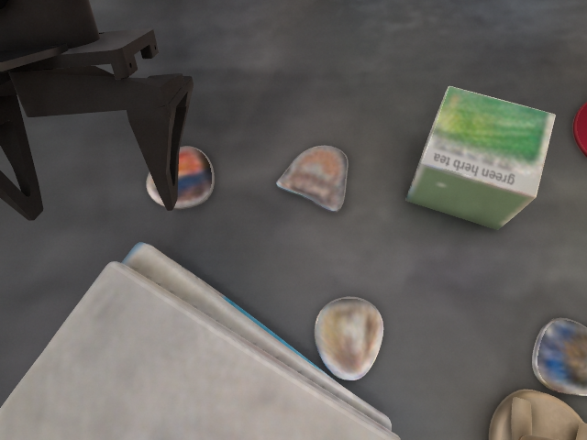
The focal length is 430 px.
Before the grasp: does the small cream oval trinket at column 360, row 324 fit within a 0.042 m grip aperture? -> no
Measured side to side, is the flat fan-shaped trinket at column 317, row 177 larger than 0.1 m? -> no
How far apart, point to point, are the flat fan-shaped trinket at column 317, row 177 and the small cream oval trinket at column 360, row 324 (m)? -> ~0.140 m
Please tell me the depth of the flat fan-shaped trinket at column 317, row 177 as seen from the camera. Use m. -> ~0.403 m
